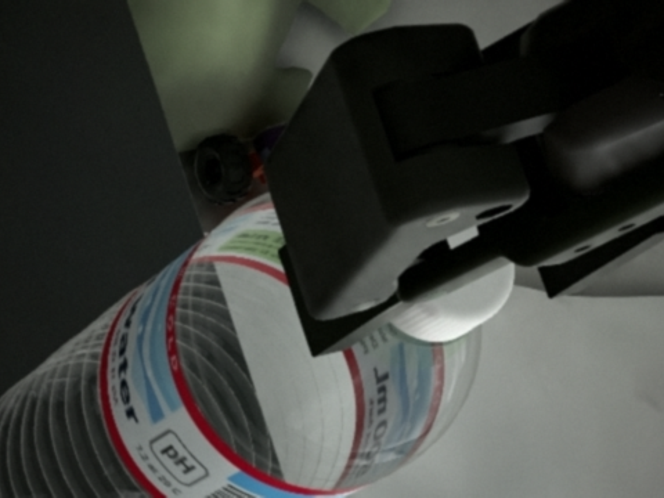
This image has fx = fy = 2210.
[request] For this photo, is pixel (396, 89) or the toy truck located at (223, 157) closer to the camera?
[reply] pixel (396, 89)
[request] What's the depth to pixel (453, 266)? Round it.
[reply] 35cm
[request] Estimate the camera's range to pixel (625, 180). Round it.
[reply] 33cm
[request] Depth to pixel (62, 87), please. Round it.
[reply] 61cm
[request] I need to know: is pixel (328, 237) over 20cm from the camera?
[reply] yes
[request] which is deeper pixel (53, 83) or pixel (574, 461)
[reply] pixel (574, 461)
